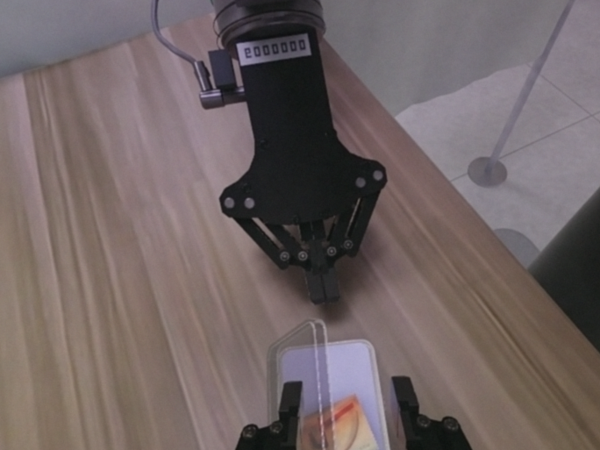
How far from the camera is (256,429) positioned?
14.3cm

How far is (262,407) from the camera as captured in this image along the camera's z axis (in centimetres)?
22.1

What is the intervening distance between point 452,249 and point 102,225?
0.26m

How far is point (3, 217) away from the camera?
1.051 ft

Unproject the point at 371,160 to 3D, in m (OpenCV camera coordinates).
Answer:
(0.039, -0.034, 0.207)

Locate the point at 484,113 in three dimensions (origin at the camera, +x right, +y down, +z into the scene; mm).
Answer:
(661, -392, 1342)

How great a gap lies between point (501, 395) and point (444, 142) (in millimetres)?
1204

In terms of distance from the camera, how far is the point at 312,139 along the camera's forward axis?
20.5 centimetres

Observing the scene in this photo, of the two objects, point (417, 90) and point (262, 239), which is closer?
point (262, 239)

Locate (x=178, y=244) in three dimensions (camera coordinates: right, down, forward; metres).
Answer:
(-0.087, 0.015, 0.289)

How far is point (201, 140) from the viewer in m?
0.34

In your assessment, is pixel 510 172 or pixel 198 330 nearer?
pixel 198 330

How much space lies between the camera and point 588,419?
7.73 inches

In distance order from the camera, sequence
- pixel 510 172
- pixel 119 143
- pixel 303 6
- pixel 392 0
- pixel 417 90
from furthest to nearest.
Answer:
pixel 510 172
pixel 417 90
pixel 392 0
pixel 119 143
pixel 303 6

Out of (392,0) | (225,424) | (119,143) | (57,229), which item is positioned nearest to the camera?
(225,424)

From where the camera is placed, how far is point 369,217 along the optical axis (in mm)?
211

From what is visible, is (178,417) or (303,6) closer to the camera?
(303,6)

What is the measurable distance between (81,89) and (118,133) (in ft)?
0.27

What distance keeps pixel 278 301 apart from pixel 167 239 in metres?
0.10

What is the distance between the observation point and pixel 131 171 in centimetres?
33.3

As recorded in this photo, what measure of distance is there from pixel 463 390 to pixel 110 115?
369mm

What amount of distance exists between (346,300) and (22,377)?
0.21 meters

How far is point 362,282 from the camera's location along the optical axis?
0.840 feet
